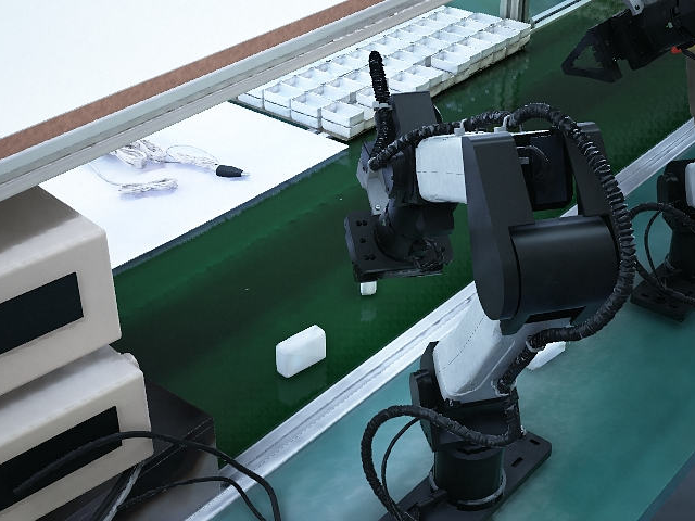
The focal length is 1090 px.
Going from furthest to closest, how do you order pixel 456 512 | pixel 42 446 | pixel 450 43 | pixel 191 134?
1. pixel 450 43
2. pixel 191 134
3. pixel 456 512
4. pixel 42 446

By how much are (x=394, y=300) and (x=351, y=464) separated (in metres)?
0.295

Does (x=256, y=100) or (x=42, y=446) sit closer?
(x=42, y=446)

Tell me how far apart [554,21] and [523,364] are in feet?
4.754

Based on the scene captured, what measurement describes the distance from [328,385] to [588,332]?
0.504 m

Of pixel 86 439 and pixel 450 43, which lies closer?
pixel 86 439

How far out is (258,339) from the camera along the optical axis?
1244mm

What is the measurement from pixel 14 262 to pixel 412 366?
1.725 ft

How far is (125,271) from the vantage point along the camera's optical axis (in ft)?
4.489

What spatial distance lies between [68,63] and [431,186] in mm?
305

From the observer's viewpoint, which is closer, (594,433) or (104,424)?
(104,424)

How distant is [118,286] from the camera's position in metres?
1.341

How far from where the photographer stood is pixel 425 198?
36.16 inches

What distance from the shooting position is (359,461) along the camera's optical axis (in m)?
1.063

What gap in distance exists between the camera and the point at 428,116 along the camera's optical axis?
101.7 centimetres

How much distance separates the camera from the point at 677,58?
1.958m

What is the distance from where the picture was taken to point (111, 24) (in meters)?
0.927

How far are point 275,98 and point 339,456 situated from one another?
2.669 feet

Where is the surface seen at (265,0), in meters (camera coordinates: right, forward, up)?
(-0.073, 0.975, 0.232)

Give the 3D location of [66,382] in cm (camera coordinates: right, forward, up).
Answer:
(-21.8, 84.9, -9.5)

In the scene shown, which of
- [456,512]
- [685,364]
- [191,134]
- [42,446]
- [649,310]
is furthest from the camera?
[191,134]

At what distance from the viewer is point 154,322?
1273mm

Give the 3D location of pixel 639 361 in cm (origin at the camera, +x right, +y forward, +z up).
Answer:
(31.8, 119.4, -11.1)
